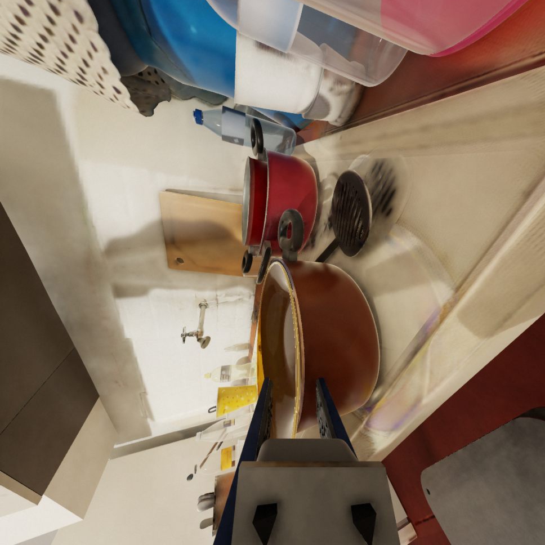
Query: How far sideways must you move the gripper to be aligned with the spot at x=311, y=224? Tell me briefly.
Result: Approximately 39 mm to the right.
Query: How far forward of the tool tip is the black slotted spoon located at x=344, y=220, along the tool axis? Tell me briefly.
Result: Approximately 75 mm.
Query: how much sideways and how much vertical for the gripper to target the black slotted spoon located at x=344, y=220
Tell me briefly.
Result: Go 69 mm to the right and 161 mm up.
Query: sideways + vertical offset from gripper axis to the spot at x=347, y=232
Tell me briefly.
Result: The offset is 71 mm to the right and 145 mm up.
Query: In gripper coordinates, how is the spot at x=369, y=214 offset from the fingertips? Tell me briefly.
Result: Estimate: 73 mm to the right, 148 mm up and 18 mm forward.
Query: Where along the depth axis is the spot at x=347, y=232, counting from the camera? Tell me briefly.
Result: Estimated at 211 mm.
